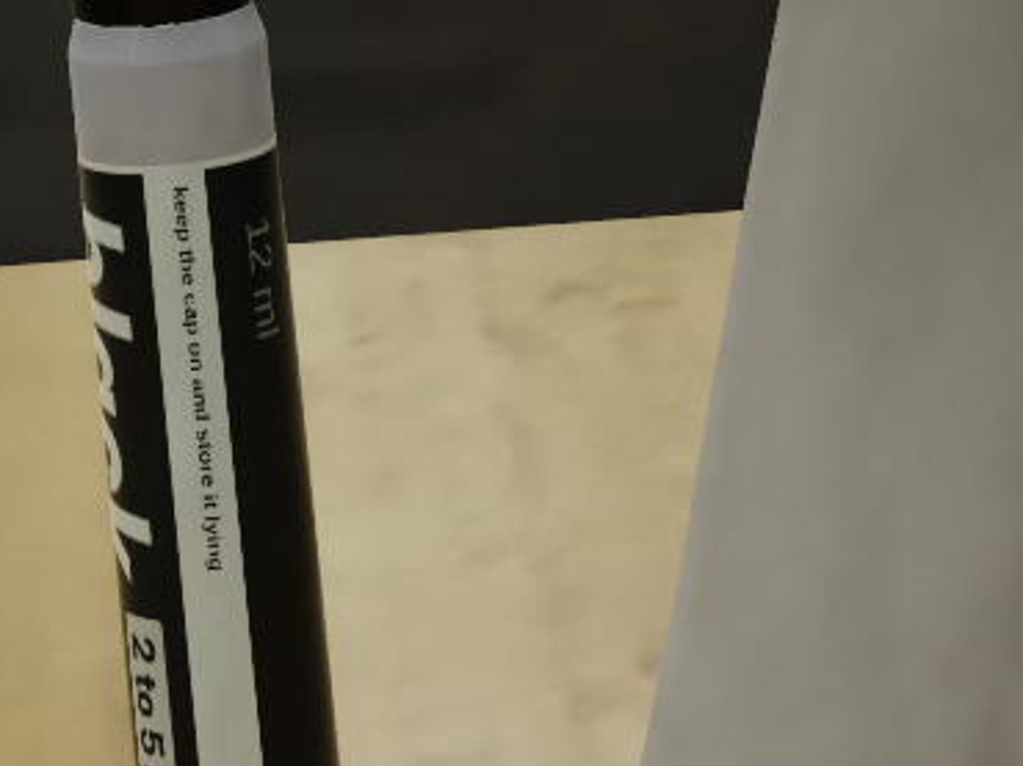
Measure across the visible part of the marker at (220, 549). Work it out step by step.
Real size ≈ 1.7 cm
Endpoints: (116, 559), (317, 540)
Apparent size = √((317 − 116)² + (559 − 540)²) = 202 px
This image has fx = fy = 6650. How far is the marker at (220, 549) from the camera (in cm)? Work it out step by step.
Depth = focal length × real size ÷ apparent size = 6650 × 1.7 ÷ 202 = 56.0 cm
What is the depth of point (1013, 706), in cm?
22.7
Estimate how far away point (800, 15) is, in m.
0.266
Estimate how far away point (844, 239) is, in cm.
25.4
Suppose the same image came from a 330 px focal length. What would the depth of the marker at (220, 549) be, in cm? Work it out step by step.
Depth = focal length × real size ÷ apparent size = 330 × 1.7 ÷ 202 = 2.8 cm
